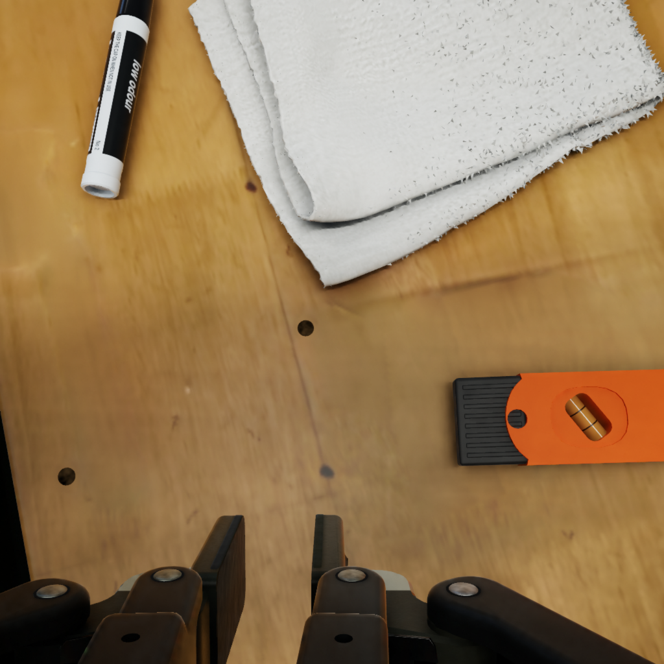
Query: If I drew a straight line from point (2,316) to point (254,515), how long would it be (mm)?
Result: 156 millimeters
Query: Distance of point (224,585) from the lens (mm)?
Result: 142 millimeters
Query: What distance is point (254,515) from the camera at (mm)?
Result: 329 millimeters
